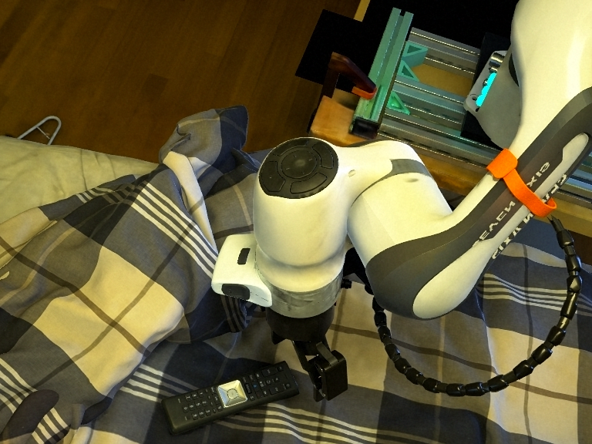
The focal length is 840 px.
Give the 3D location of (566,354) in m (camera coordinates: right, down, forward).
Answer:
(0.404, 0.198, 1.259)

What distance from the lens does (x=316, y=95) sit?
236.9 cm

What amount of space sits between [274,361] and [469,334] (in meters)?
0.287

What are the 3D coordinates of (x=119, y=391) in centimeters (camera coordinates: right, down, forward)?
(-22.8, 21.9, 109.6)

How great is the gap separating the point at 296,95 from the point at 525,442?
1.392 meters

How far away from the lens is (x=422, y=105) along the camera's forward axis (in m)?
1.350

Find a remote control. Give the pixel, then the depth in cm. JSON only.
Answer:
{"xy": [229, 397], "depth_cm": 112.2}

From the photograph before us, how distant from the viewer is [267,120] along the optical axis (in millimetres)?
2286

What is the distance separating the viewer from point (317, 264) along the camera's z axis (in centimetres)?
78.1

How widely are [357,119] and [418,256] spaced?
24.33 inches

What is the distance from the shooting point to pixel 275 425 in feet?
3.698

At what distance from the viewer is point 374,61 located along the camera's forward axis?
1.375 m

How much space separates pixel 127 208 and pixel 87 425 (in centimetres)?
27.5

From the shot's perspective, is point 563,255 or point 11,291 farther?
point 563,255

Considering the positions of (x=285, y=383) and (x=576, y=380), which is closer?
(x=285, y=383)

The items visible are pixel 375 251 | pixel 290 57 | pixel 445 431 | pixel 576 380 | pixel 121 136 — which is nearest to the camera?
pixel 375 251

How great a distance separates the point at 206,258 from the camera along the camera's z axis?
41.86 inches

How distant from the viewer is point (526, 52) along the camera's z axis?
0.698 meters
